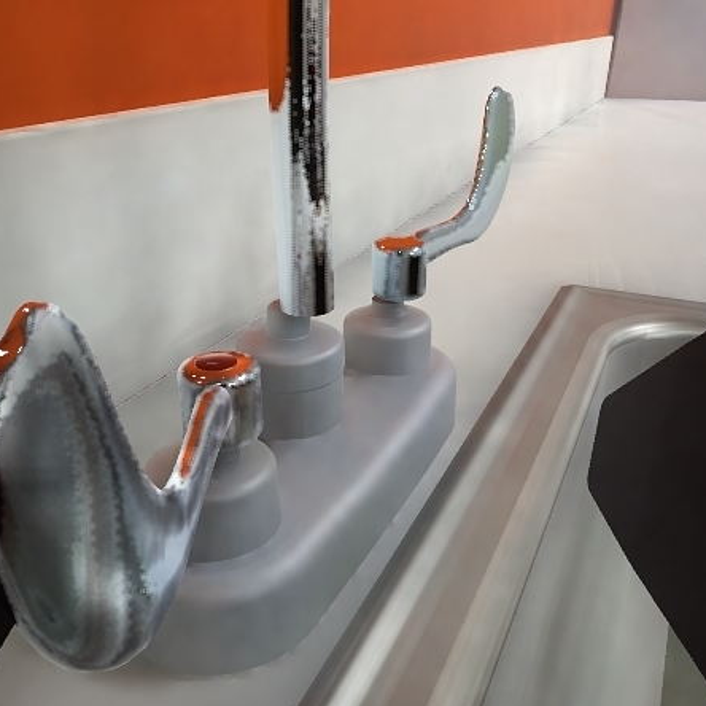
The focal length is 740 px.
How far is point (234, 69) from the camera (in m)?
0.326
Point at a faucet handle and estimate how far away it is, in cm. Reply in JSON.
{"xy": [395, 283], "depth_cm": 23.8}
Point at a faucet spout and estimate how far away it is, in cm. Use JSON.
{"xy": [299, 212], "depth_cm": 18.8}
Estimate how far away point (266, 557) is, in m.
0.168
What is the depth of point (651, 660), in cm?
31.2
